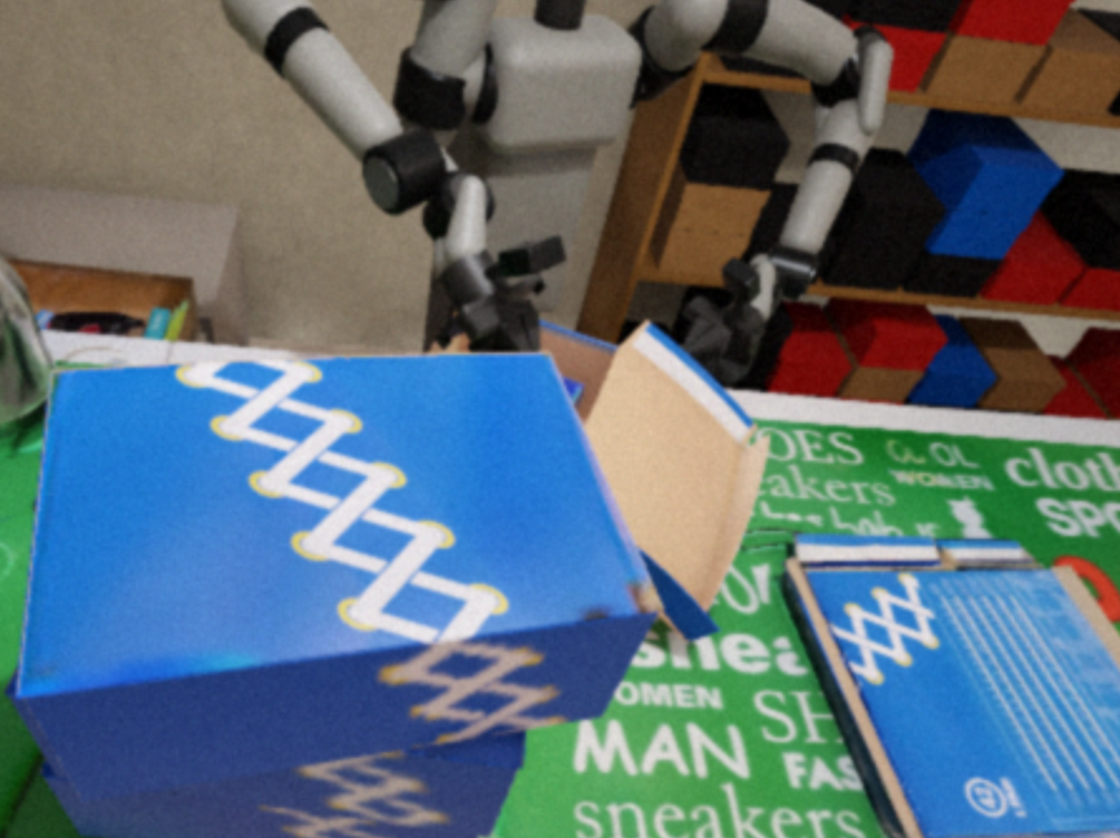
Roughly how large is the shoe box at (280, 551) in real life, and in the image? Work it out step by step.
True size ≈ 31.8 cm
Edge pixels: (25, 593), (614, 498)
Size in the image = √((614 - 25)² + (593 - 498)²) = 597 px
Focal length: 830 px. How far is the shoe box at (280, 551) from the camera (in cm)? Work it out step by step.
Depth = focal length × true size / size in the image = 830 × 31.8 / 597 = 44.2 cm
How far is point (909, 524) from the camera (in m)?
1.030
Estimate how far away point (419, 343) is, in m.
2.694
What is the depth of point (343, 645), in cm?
40.8
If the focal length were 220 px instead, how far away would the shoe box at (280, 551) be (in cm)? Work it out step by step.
Depth = focal length × true size / size in the image = 220 × 31.8 / 597 = 11.7 cm
